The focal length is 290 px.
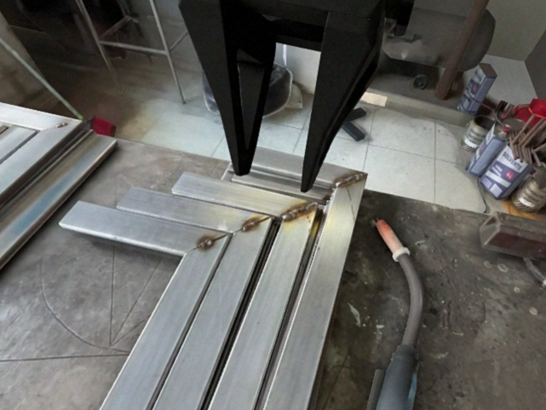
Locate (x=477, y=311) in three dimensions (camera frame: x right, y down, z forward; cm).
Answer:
(26.2, 13.6, 32.0)

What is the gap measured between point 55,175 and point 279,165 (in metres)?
0.32

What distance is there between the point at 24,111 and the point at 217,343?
0.49m

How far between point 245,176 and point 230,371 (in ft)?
0.94

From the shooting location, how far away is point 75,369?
0.32 m

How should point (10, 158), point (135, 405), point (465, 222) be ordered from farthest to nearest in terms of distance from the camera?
point (10, 158) → point (465, 222) → point (135, 405)

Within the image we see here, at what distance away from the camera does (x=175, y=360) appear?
0.969ft

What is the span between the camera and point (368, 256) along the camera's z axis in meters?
0.38

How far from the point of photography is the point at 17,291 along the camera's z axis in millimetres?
380

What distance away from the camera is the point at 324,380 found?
0.29 metres

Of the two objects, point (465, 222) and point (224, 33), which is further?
point (465, 222)

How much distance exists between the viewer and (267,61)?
183mm

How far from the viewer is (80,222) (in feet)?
1.32

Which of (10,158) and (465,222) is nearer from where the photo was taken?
(465,222)

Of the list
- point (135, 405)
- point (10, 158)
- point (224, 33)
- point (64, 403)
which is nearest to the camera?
point (224, 33)

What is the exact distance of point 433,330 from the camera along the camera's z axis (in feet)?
1.02

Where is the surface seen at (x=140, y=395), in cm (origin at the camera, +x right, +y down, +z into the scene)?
(-11.6, 17.5, 26.8)

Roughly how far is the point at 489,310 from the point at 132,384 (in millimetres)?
407

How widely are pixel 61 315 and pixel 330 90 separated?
38.2cm

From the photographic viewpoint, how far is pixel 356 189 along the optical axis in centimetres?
42.3

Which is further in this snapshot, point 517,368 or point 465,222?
point 465,222

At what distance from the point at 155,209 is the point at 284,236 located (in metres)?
0.17

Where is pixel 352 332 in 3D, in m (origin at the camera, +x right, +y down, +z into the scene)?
(0.095, 0.151, 0.317)
